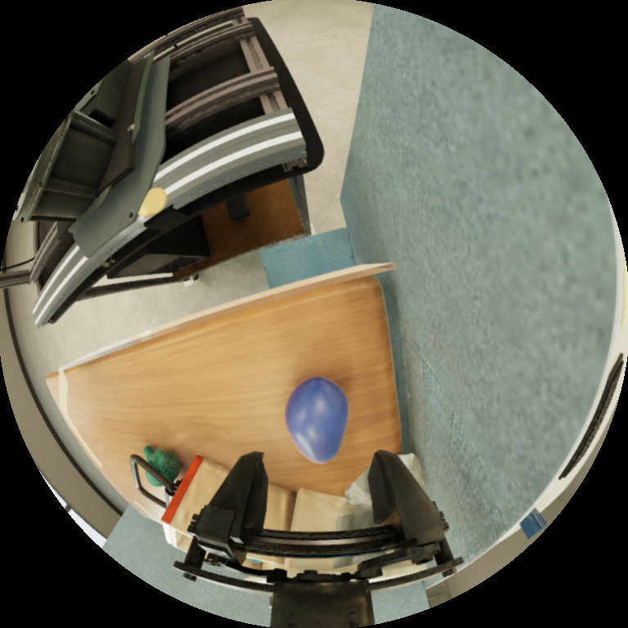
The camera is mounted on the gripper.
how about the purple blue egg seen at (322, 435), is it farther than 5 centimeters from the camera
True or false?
true
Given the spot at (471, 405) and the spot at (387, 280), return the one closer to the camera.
spot at (471, 405)
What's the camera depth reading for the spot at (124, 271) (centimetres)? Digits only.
36.0
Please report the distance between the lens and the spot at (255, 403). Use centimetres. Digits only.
15.3
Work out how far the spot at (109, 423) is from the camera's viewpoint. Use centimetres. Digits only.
17.1
